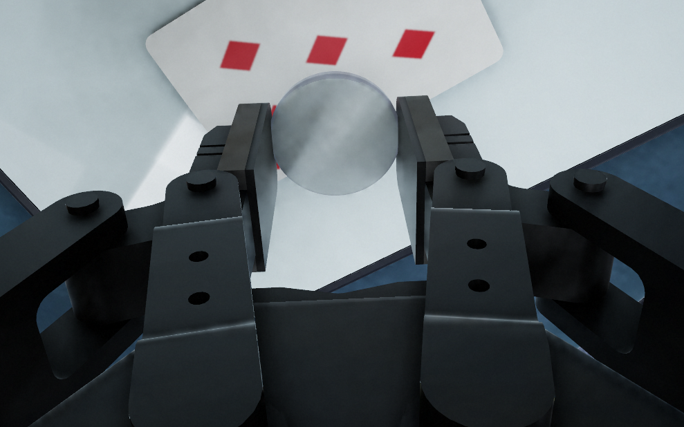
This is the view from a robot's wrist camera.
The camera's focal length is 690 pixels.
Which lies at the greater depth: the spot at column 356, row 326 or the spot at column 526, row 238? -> spot at column 526, row 238
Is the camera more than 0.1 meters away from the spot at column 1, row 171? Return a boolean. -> true
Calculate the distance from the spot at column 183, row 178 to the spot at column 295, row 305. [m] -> 0.041
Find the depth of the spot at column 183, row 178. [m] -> 0.118
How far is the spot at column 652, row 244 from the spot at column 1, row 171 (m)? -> 0.192
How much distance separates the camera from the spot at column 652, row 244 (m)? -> 0.094
